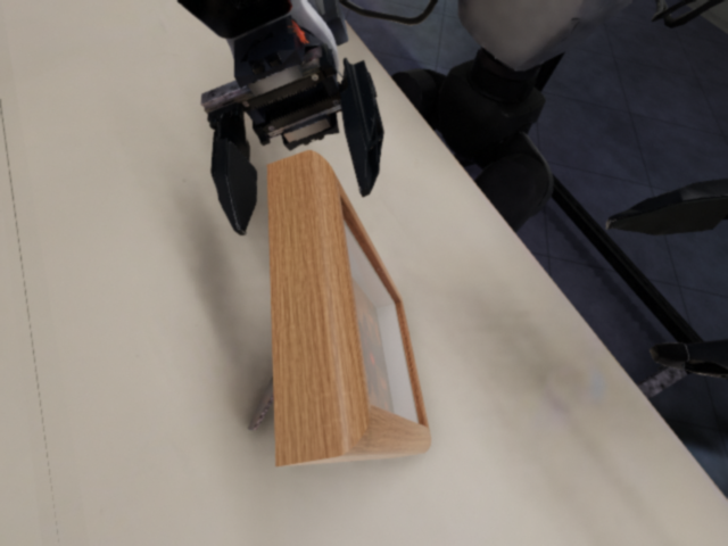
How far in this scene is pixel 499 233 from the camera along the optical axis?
368 millimetres

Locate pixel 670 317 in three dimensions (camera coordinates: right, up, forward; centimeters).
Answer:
(94.3, -13.8, 114.8)

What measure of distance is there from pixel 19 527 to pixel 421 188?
38.5 centimetres

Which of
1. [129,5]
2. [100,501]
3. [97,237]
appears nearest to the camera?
[100,501]

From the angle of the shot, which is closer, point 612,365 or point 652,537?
point 652,537

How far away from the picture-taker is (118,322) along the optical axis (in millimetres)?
276

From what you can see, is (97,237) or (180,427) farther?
(97,237)

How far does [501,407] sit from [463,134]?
1.355 ft

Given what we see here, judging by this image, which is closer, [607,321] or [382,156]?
[382,156]

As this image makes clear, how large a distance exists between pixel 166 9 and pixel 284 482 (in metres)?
0.557

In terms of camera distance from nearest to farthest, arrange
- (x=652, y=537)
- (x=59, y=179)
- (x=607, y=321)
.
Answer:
(x=652, y=537) → (x=59, y=179) → (x=607, y=321)

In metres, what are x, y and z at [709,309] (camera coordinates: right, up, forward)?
(1.242, -0.133, 1.342)

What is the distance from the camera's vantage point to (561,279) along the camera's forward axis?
1.316 m

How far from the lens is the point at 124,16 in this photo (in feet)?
1.482

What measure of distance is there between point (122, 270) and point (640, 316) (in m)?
1.523

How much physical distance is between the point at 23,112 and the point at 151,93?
0.377 feet

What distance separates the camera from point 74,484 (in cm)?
22.6

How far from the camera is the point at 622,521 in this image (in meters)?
0.258

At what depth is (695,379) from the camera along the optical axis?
1198mm

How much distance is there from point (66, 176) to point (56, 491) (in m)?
0.254

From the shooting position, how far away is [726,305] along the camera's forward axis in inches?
53.67

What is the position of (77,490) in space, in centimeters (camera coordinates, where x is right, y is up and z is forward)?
(-17.2, -13.1, 22.5)

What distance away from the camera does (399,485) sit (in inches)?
9.85
